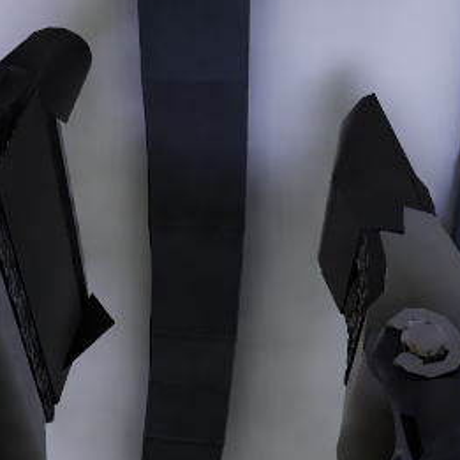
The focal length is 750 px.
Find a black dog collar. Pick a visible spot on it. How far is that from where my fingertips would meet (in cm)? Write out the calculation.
Where the fingertips would meet: pixel (212, 129), depth: about 13.4 cm
Black dog collar: pixel (194, 353), depth: about 18.4 cm
Forward = object depth - fingertip depth = 18.4 - 13.4 = 5.0 cm
Right of the fingertips: about -0.5 cm
Down from the fingertips: about 5.4 cm
Total distance = sqrt(forward^2 + right^2 + down^2) = sqrt(5.0^2 + (-0.5)^2 + 5.4^2) = 7.4 cm
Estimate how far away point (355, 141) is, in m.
0.119
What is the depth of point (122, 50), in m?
0.154
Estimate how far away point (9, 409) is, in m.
0.090
